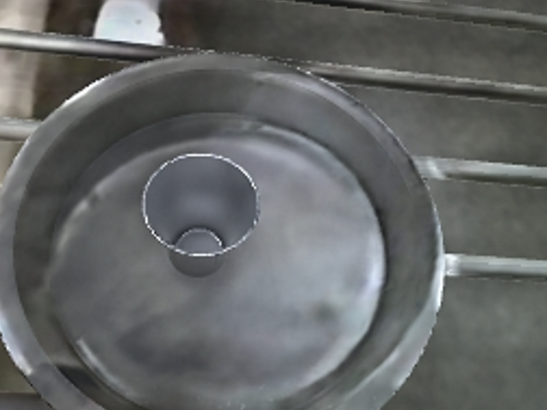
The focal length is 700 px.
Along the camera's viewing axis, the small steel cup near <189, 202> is 429 mm out.
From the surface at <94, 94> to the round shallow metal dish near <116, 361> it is 168 mm.
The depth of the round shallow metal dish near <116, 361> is 415 mm.
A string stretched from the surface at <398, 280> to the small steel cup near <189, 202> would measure 139 mm.
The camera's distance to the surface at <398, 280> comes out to 443 mm.
